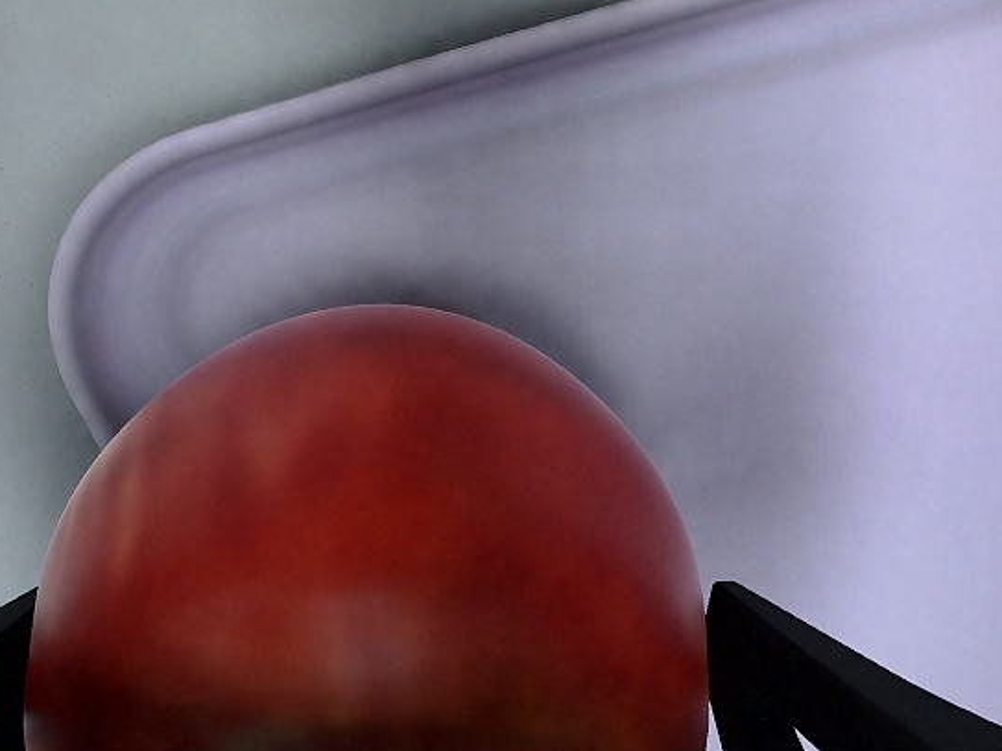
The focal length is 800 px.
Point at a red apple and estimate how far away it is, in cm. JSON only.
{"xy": [296, 740], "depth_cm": 6.9}
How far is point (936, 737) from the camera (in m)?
0.071
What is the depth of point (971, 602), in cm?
16.1
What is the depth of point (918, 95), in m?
0.116
